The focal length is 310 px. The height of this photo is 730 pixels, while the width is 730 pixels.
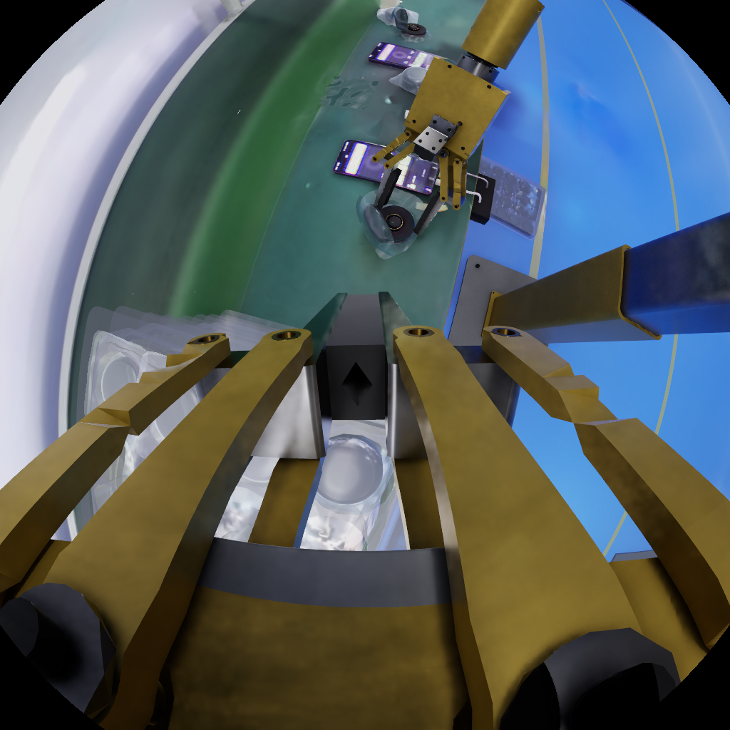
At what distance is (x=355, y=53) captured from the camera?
39.7cm

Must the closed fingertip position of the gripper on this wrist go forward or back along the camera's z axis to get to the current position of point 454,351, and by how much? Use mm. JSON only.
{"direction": "back", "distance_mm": 85}

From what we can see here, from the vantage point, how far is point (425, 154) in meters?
0.267

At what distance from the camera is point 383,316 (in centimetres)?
9.0

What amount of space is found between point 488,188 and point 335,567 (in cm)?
55.5

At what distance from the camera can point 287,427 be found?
0.203ft

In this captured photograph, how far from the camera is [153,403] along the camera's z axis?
38 millimetres

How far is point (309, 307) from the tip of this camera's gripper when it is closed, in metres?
0.305

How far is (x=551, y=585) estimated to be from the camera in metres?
0.013

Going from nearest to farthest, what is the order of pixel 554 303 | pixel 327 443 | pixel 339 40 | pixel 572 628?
pixel 572 628, pixel 327 443, pixel 339 40, pixel 554 303

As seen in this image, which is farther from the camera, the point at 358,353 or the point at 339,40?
the point at 339,40

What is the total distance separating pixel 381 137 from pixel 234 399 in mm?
529

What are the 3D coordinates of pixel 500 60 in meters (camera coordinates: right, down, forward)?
(0.126, -0.283, 0.166)

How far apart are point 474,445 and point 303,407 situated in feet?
0.132

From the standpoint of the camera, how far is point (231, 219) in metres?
0.417

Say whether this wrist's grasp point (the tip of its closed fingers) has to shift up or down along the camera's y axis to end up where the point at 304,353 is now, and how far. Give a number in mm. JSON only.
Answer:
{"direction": "down", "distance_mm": 19}

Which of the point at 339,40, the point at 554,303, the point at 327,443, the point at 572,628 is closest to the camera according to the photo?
the point at 572,628

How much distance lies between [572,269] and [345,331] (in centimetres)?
76.8

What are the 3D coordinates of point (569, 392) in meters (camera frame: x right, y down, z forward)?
(0.027, 0.004, 0.035)

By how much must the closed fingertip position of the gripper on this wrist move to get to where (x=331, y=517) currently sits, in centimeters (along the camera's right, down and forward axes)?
(-2.9, 15.3, 11.1)

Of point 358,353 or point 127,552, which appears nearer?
point 127,552

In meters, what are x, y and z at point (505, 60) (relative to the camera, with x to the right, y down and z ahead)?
(0.131, -0.285, 0.166)

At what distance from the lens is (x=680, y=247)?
0.916ft

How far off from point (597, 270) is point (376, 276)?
496 millimetres

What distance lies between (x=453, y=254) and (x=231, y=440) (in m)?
0.446

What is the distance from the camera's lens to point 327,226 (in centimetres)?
41.7

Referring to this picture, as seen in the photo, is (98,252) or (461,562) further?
(98,252)
